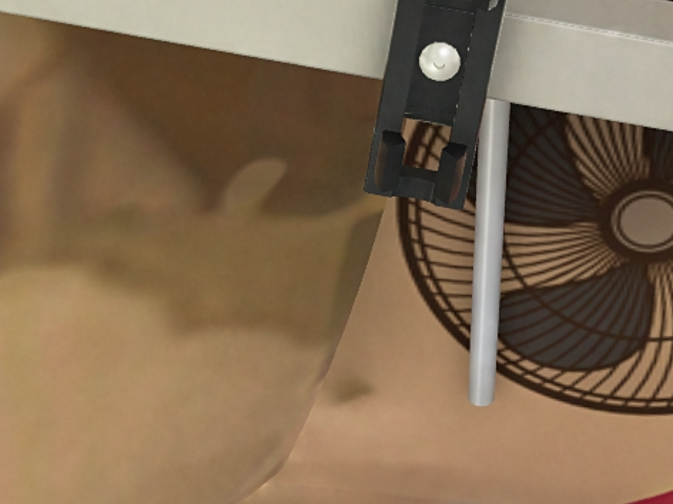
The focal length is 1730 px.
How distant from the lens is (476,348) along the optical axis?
46.3cm

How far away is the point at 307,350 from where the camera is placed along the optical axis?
0.393m

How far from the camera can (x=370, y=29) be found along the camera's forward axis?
25.1 centimetres

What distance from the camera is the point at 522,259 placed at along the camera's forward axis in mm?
453

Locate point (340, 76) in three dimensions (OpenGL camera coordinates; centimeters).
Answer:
(0.1, 3.4, -34.0)

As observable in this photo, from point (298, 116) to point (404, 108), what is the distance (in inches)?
3.67

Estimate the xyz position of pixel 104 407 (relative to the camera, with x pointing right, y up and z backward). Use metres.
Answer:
(-0.046, -0.031, -0.347)

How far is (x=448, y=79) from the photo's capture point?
247 millimetres

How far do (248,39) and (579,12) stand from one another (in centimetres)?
4.8

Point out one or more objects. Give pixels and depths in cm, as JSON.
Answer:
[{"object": "light grey rod", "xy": [495, 145], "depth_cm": 42.6}]

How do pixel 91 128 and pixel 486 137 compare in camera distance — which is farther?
pixel 486 137

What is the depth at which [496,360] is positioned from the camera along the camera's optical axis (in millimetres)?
474

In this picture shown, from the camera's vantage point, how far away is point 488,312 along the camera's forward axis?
455 millimetres

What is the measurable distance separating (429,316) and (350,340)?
0.95 inches

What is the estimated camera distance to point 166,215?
0.330 meters

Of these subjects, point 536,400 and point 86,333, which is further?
point 536,400

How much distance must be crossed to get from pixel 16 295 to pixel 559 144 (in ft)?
0.549
